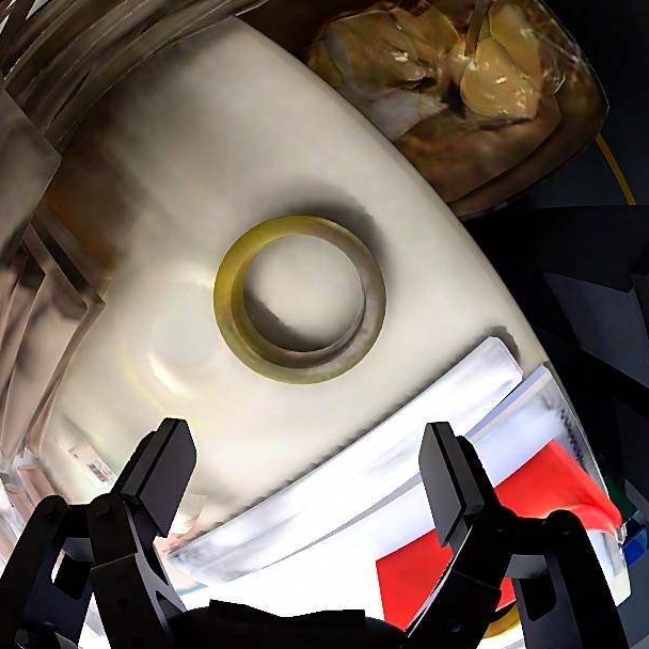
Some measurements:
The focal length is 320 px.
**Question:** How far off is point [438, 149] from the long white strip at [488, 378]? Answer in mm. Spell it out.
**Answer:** Four hundred twenty-one millimetres

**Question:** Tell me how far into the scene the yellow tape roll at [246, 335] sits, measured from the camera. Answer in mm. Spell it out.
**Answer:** One hundred seventy-three millimetres

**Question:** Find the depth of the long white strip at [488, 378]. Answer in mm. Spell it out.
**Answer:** One hundred seventy-nine millimetres

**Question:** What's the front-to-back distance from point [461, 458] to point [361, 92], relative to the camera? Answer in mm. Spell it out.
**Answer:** Three hundred thirty millimetres

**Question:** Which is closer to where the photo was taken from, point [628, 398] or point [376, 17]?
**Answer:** Point [376, 17]

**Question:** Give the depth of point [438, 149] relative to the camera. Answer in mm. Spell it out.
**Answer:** Four hundred forty-three millimetres

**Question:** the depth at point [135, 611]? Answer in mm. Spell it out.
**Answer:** Thirty-four millimetres

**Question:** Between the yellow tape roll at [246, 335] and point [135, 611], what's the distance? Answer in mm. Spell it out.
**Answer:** One hundred forty-six millimetres

